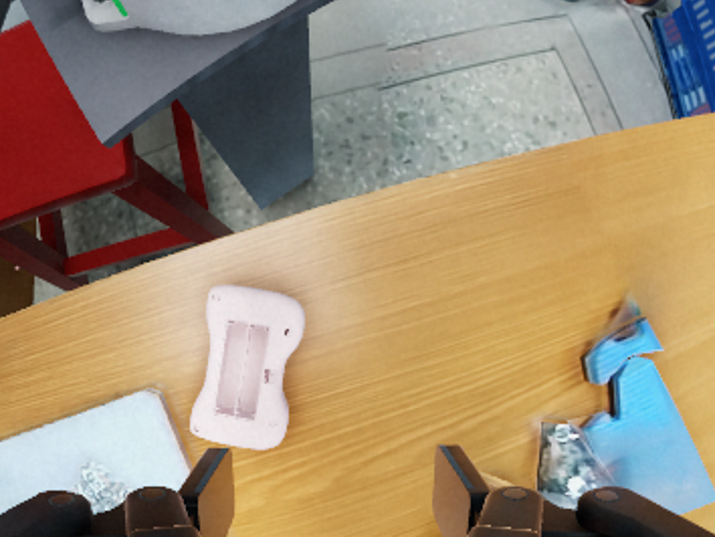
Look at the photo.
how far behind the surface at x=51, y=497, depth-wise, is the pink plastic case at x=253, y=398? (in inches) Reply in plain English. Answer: Roughly 7.0 inches.
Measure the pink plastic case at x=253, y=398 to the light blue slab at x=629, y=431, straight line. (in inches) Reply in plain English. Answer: Roughly 8.7 inches.
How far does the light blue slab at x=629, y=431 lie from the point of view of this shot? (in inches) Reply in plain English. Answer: Around 10.1 inches.
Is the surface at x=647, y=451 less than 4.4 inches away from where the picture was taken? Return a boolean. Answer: false
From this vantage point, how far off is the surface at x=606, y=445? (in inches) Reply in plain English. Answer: Approximately 10.0 inches.
